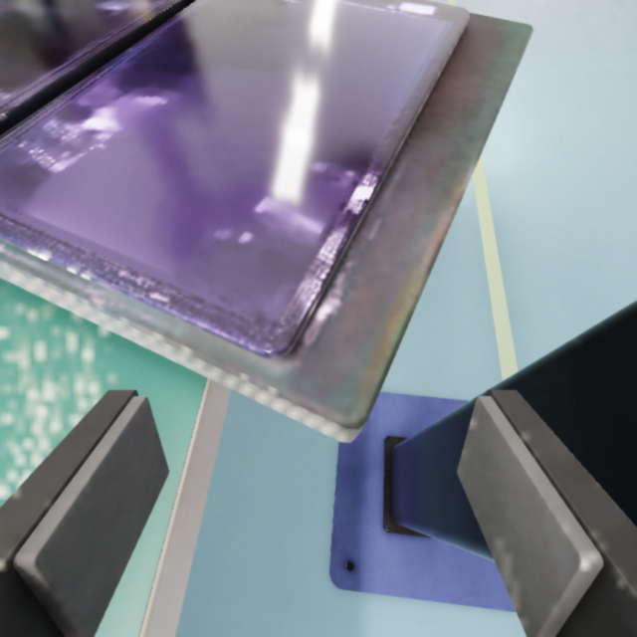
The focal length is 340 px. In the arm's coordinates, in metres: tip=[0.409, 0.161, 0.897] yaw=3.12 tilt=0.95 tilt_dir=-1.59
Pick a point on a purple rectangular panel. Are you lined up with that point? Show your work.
Purple rectangular panel: pixel (189, 125)
Spot straight below the gripper: (318, 486)
Offset right in the image ~ -0.057 m
Offset up in the image ~ 0.135 m
Image right, in the arm's axes = (cos(yaw), sin(yaw)) = (cos(3.12), sin(3.12)) = (-1.000, 0.022)
Image up, in the arm's axes = (-sin(yaw), cos(yaw)) = (-0.022, -1.000)
Move = offset right * image right + offset up * image up = -0.057 * (-1.000, 0.022) + 0.135 * (-0.022, -1.000) = (0.054, -0.136) m
New position = tip + move = (0.409, 0.161) + (0.054, -0.136) = (0.463, 0.025) m
Length of the move = sqrt(0.054**2 + (-0.136)**2) = 0.146 m
Lined up (within 0.02 m)? 0.146 >= 0.02, so no
